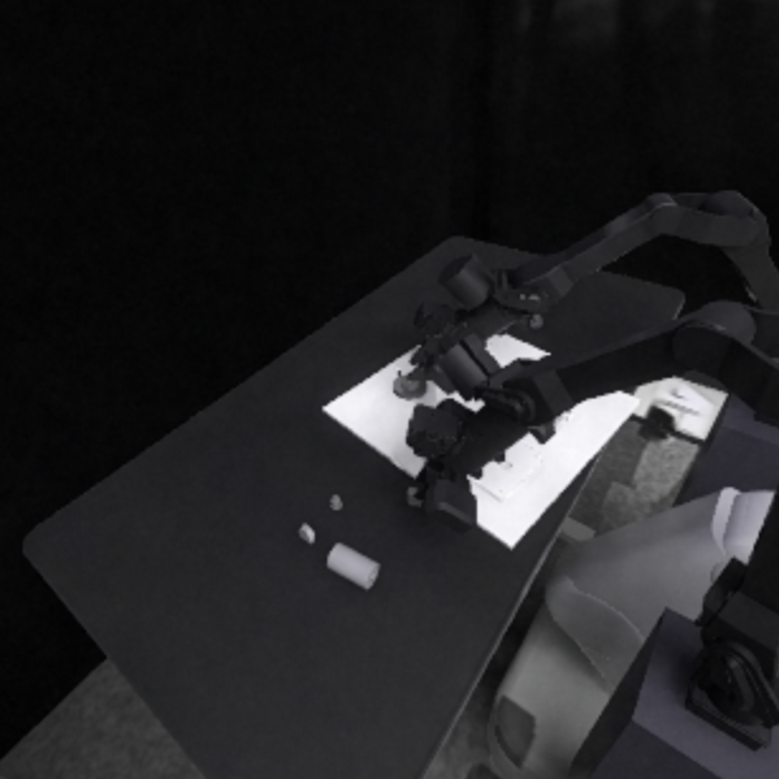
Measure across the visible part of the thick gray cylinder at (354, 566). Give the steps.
Physical size ≈ 6.3 cm
Edges: (330, 553), (375, 578)
Size in pixels = sqrt((375 - 330)^2 + (578 - 553)^2) = 51 px
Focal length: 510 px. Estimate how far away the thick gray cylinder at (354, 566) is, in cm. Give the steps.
Depth = focal length * physical size / size in pixels = 510 * 6.3 / 51 = 63.0 cm
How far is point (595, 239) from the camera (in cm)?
68.9
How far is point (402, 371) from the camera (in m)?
0.950
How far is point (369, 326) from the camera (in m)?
1.091
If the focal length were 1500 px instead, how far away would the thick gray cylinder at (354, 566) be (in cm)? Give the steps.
Depth = focal length * physical size / size in pixels = 1500 * 6.3 / 51 = 185.3 cm
